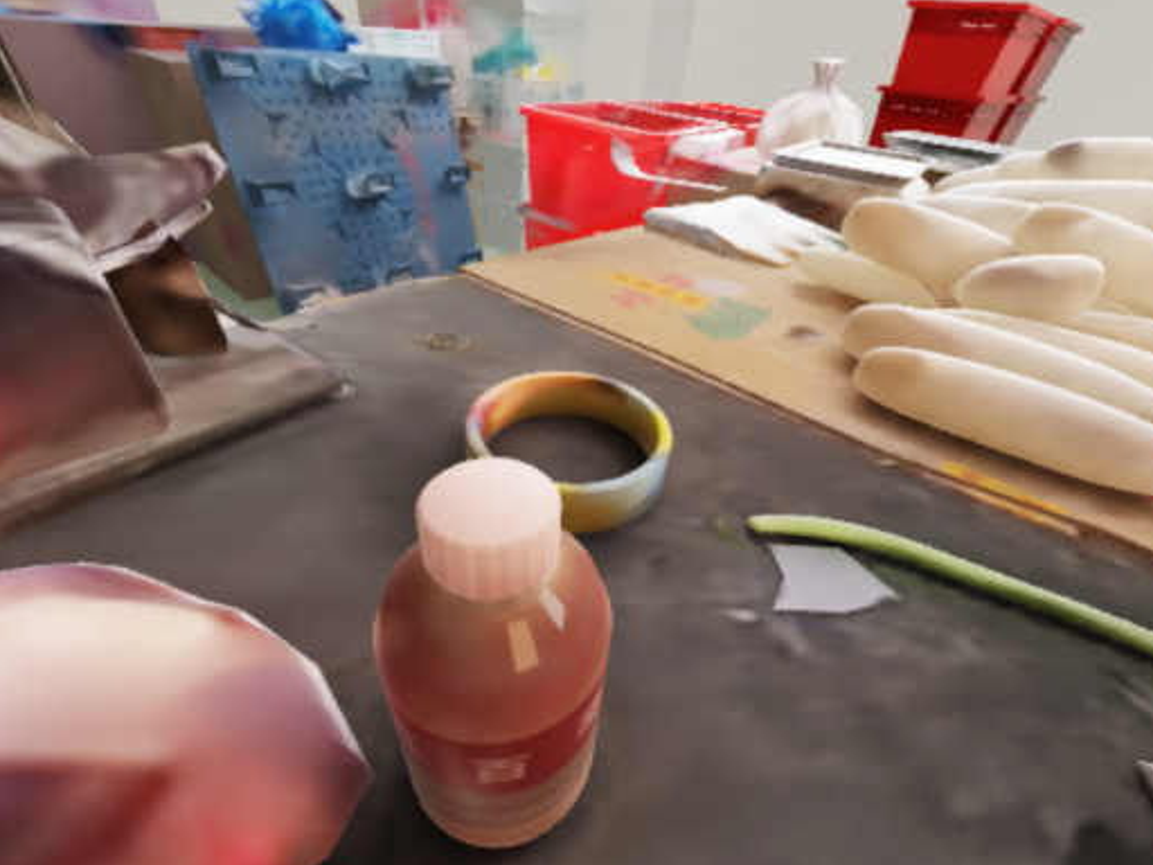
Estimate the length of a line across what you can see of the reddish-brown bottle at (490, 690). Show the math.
Physical span ≈ 6.5 cm
Endpoints: (387, 697), (603, 683)
Span in the image = √((603 − 387)² + (697 − 683)²) = 216 px
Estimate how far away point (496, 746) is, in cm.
15.0
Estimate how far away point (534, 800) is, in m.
0.18
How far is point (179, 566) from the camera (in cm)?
29.6
